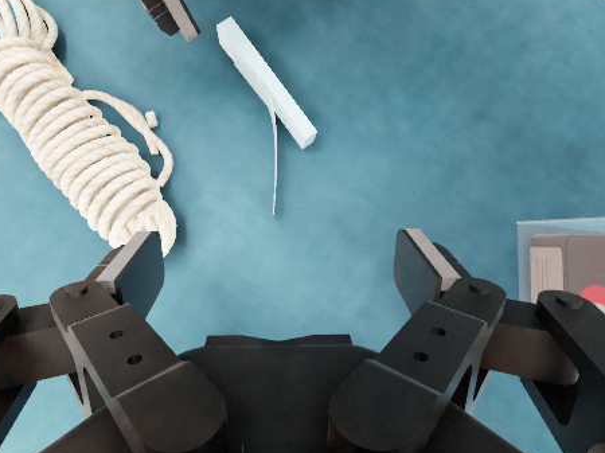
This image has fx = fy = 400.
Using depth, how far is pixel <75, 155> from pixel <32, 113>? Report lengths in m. about 0.030 meters
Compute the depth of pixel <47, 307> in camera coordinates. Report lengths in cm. about 10.0 centimeters
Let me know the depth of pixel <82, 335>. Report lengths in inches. about 2.9 inches
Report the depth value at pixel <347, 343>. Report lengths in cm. about 8.6 centimeters
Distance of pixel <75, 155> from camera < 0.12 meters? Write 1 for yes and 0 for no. 0
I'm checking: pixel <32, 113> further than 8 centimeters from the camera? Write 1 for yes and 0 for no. 1
